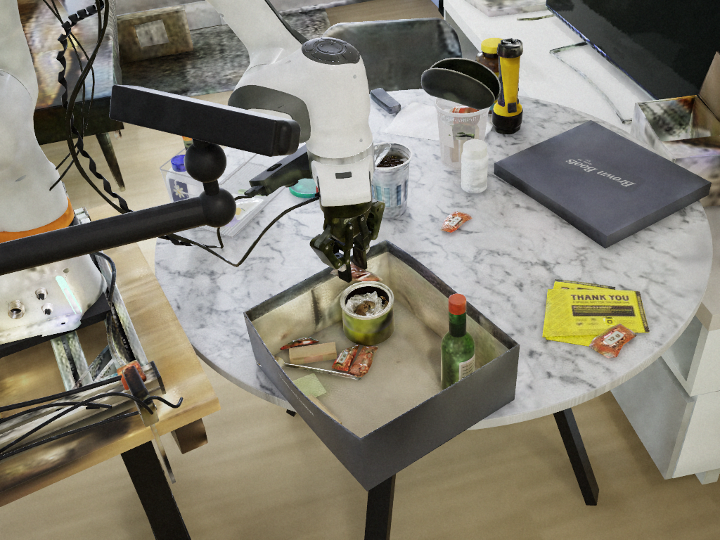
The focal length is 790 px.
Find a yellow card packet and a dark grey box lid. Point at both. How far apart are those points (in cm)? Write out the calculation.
Yellow card packet: at (565, 317), depth: about 127.6 cm
Dark grey box lid: at (613, 192), depth: about 149.4 cm
Gap in the image plane: about 26.9 cm
Depth gap = 149.4 - 127.6 = 21.8 cm
Straight-line distance = sqrt(gap in the image plane^2 + depth gap^2) = sqrt(26.9^2 + 21.8^2) = 34.6 cm
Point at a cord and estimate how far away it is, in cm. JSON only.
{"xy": [131, 396], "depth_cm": 101.2}
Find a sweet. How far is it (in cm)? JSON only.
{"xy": [621, 335], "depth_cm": 123.0}
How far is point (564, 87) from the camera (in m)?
2.180
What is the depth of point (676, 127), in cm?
185.8
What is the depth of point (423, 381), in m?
1.193
